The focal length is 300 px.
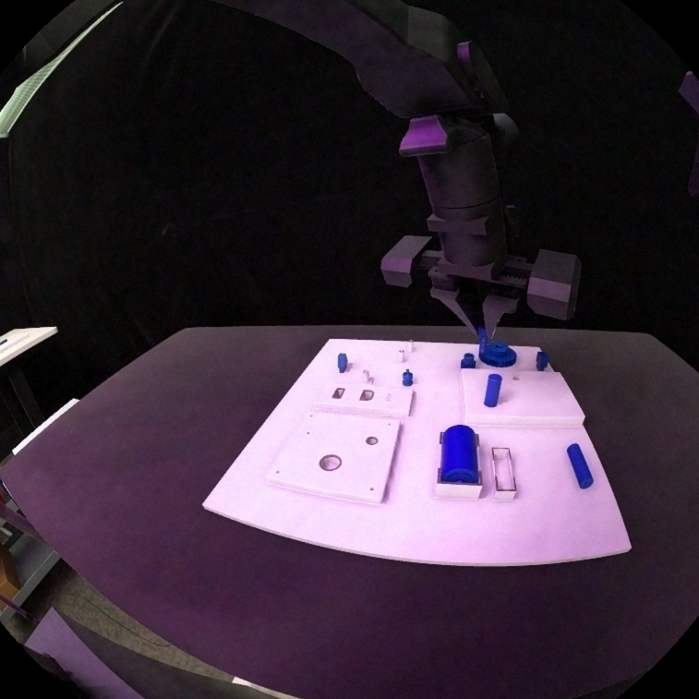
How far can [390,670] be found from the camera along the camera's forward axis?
11.1cm

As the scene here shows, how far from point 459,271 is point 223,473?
29.9 centimetres

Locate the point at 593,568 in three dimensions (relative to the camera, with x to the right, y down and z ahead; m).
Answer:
(0.190, 0.170, 0.138)

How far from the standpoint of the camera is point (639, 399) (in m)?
0.30

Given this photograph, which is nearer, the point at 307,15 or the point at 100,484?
the point at 307,15

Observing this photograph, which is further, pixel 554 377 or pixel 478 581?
pixel 554 377

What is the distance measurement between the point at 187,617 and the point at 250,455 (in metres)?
0.18

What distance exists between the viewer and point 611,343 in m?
0.45

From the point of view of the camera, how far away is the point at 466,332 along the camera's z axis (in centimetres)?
55.6

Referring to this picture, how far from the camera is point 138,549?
0.19 metres

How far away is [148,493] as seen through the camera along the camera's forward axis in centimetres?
24.9

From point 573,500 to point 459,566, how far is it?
0.12 meters

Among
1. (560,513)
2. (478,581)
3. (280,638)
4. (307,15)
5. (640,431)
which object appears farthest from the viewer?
(640,431)

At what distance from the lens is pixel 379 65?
118mm

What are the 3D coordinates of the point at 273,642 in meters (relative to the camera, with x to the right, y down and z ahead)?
(-0.050, 0.195, 0.131)

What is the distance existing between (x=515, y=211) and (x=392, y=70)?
0.594 feet

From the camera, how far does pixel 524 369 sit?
40.3 cm
